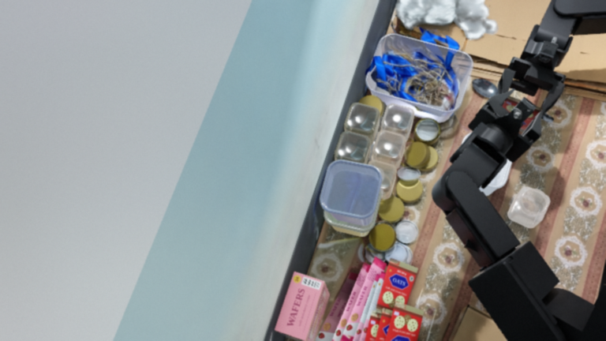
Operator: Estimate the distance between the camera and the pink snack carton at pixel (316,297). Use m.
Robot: 1.11 meters
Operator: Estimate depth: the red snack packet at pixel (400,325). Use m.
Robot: 1.23 meters
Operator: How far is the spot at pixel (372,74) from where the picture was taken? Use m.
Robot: 1.35 meters
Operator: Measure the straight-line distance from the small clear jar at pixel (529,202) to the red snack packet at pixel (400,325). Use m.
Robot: 0.39 meters
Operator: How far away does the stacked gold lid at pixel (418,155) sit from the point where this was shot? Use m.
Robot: 1.34 meters
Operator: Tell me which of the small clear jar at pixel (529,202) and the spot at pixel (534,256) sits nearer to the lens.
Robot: the spot at pixel (534,256)
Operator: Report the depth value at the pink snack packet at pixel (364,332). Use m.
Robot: 1.22 meters
